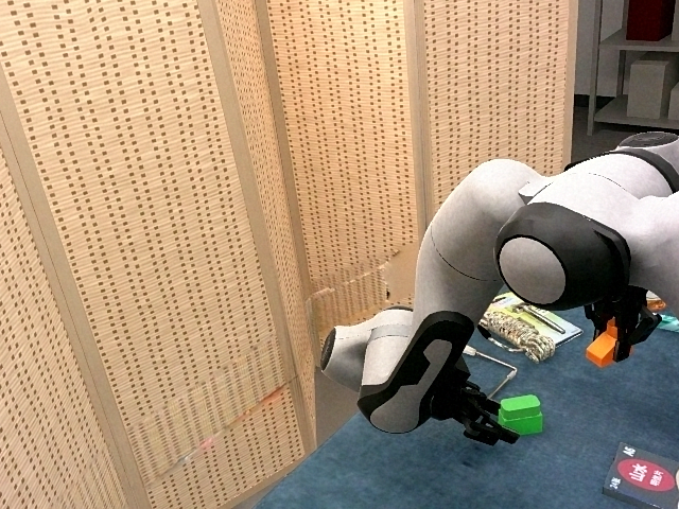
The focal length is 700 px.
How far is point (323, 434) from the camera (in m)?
2.275
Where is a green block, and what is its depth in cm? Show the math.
Pixel: (520, 411)
Opposite edges: (498, 419), (540, 412)
Size in pixels = √((540 - 498)² + (419 - 412)²) = 43 px
Real size ≈ 6.7 cm
Depth = focal length · real size / size in pixels = 700 · 6.7 / 43 = 109.1 cm
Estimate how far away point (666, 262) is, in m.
0.584
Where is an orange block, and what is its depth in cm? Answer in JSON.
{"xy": [601, 347], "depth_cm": 107.8}
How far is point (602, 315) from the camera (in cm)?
107.0
